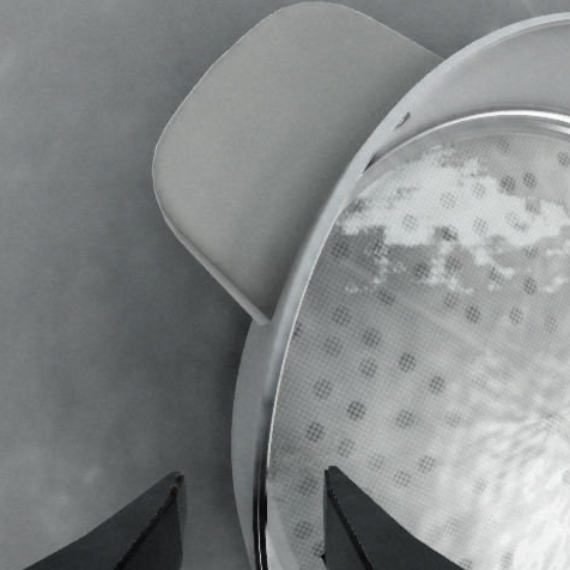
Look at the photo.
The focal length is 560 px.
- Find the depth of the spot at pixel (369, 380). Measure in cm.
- Roughly 17.8 cm from the viewpoint.
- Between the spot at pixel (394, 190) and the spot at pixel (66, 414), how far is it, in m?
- It comes to 0.133 m.
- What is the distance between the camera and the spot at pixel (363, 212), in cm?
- Estimated at 18.3 cm.
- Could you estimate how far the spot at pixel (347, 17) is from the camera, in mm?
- 123 mm or so.
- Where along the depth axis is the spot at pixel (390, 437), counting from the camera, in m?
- Its depth is about 0.177 m.
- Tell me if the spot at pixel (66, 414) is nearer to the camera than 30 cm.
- yes
